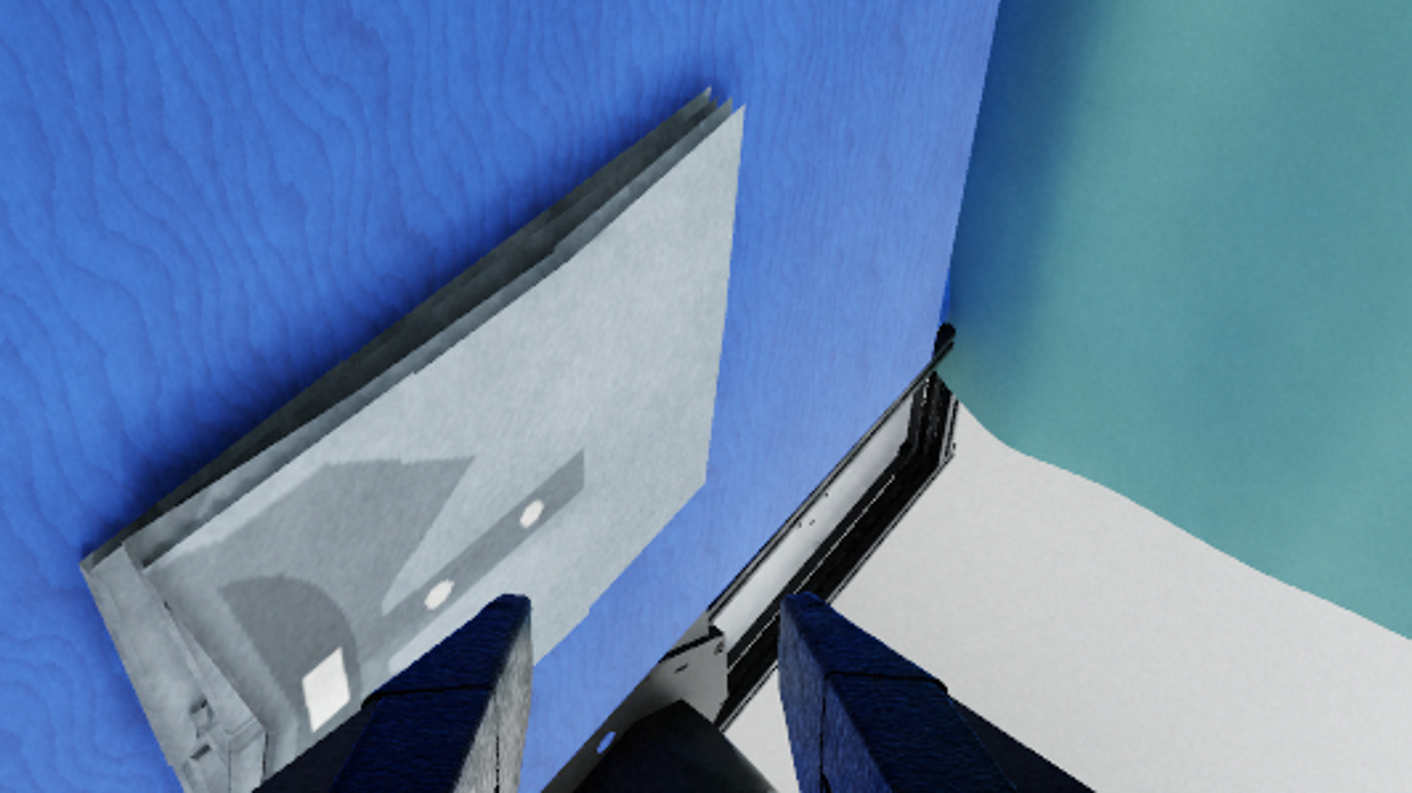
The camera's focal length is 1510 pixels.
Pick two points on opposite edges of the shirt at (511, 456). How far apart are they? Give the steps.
Actual size ≈ 20.4 cm
Endpoints: (151, 726), (726, 297)
Size in pixels = √((726 − 151)² + (726 − 297)²) = 717 px
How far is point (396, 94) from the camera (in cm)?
32.2
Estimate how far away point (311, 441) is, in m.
0.330
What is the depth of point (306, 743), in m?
0.385
